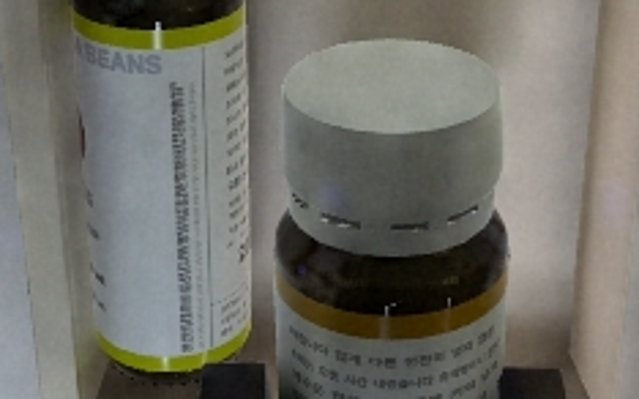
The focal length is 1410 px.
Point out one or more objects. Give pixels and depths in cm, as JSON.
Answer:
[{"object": "white bottle", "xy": [157, 209], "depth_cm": 20.0}]

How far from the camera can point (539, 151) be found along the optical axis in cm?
22.0

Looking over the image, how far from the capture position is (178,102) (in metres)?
0.192

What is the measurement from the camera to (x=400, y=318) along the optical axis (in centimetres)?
13.4

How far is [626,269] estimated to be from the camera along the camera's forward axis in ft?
0.662

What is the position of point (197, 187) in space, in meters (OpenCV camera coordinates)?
(-0.017, -0.002, 0.199)

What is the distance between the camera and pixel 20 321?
9.58 inches

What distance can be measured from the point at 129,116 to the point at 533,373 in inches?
2.85

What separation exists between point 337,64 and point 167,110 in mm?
58

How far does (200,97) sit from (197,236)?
0.071ft

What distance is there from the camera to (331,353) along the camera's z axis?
13.8 centimetres

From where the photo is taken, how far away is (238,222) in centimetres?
20.8

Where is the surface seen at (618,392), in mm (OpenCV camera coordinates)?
(45, 29, 211)

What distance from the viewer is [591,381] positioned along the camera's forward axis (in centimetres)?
22.3
